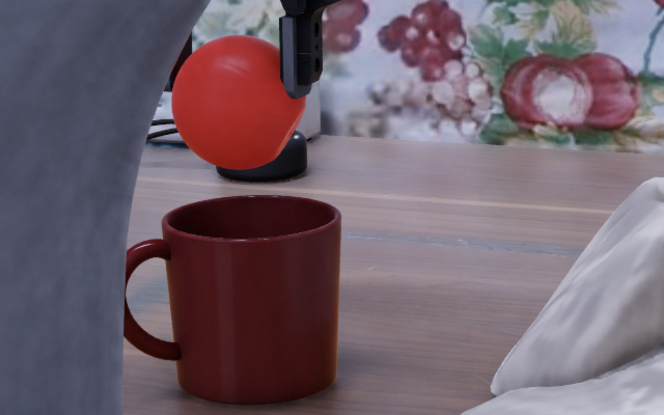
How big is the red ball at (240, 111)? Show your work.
True span ≈ 6.2 cm
Edge pixels: (203, 44), (269, 162)
Span in pixels = √((269 − 203)² + (162 − 44)²) = 135 px
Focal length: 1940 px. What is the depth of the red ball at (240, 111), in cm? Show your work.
Distance = focal length × true span / span in pixels = 1940 × 6.2 / 135 = 89.1 cm
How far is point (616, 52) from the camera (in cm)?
139.2
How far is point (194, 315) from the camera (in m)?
0.895
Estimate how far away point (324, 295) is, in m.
0.900
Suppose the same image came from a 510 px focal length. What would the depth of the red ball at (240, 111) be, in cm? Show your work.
Distance = focal length × true span / span in pixels = 510 × 6.2 / 135 = 23.4 cm
